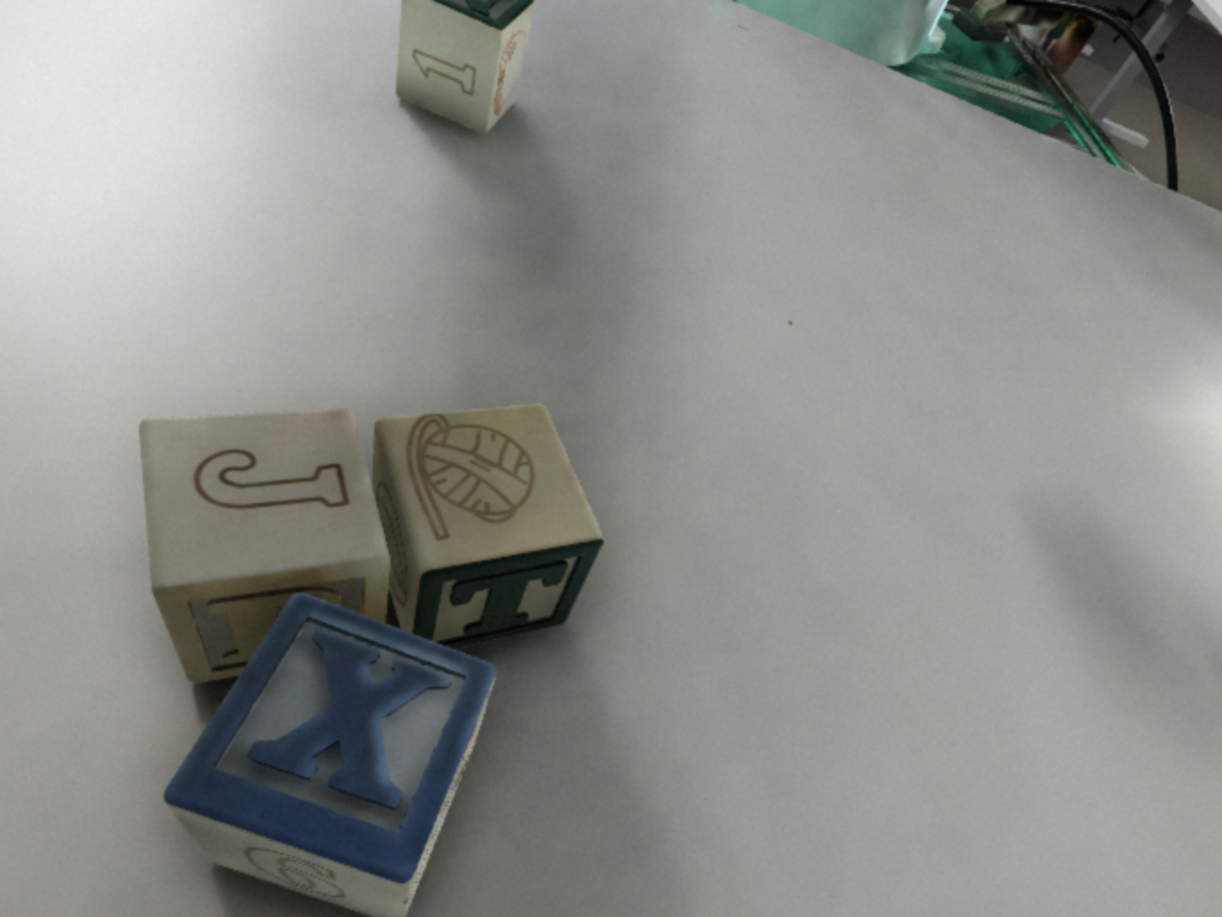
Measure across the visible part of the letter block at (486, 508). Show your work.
True size ≈ 4.1 cm
Opposite edges: (470, 410), (509, 636)
Size in pixels = √((509 − 470)² + (636 − 410)²) = 229 px
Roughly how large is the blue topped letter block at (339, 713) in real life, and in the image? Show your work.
True size ≈ 3.7 cm
Opposite edges: (276, 882), (375, 619)
Size in pixels = √((375 − 276)² + (882 − 619)²) = 281 px
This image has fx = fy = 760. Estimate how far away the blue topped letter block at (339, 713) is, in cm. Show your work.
Distance from the camera = focal length × true size / size in pixels = 760 × 3.7 / 281 = 10.0 cm
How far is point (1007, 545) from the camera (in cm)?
20.1
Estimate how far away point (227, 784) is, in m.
0.086
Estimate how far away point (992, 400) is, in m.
0.238
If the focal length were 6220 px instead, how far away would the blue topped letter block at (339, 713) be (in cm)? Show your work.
Distance from the camera = focal length × true size / size in pixels = 6220 × 3.7 / 281 = 81.9 cm
